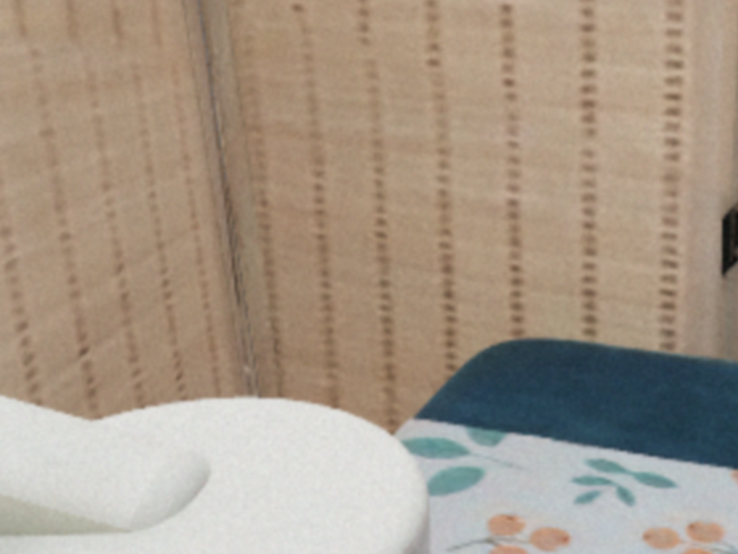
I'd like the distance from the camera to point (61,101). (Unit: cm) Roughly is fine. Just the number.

75

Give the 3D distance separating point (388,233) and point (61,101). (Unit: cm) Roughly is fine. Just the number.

31

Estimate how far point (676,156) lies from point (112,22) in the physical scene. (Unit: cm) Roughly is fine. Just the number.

43

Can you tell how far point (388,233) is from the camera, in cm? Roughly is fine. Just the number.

94

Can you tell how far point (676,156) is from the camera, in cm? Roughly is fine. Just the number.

79

